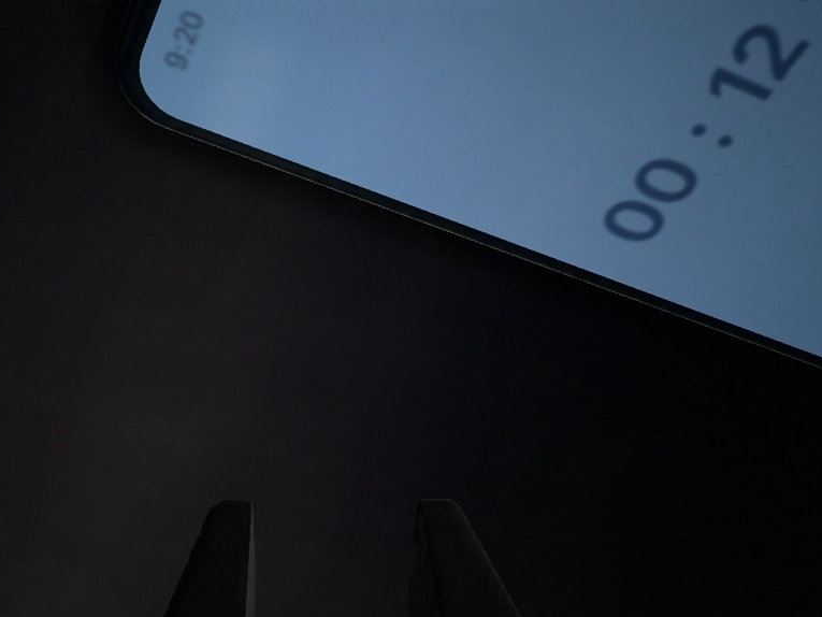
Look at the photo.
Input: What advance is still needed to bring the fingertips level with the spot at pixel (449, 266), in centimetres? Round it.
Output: Approximately 7 cm.
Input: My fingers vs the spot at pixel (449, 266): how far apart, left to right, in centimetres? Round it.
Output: Right: 2 cm.
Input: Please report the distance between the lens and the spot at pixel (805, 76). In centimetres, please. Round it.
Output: Approximately 14 cm.
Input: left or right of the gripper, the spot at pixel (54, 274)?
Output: Left.
